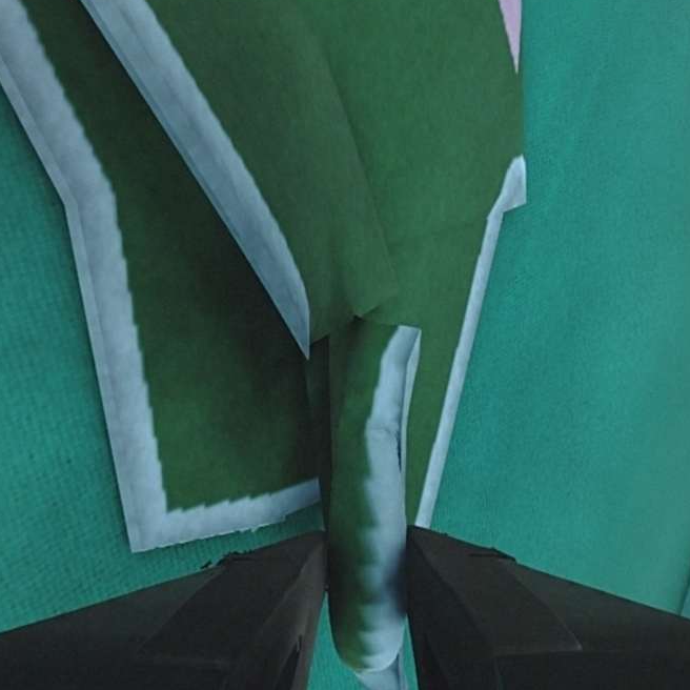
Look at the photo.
I need to know if point (433, 60) is closer than 10 cm to the camera.
No
Which is farther out, point (76, 498) or point (624, 127)?
Point (624, 127) sits farther back.
What's the distance from my viewpoint to point (32, 96)?
It's roughly 13.3 cm from the lens.
which one closer to camera, point (384, 295) or point (189, 622)?
Going with point (189, 622).
Quick one: depth of point (243, 326)?
Close to 17.1 cm.
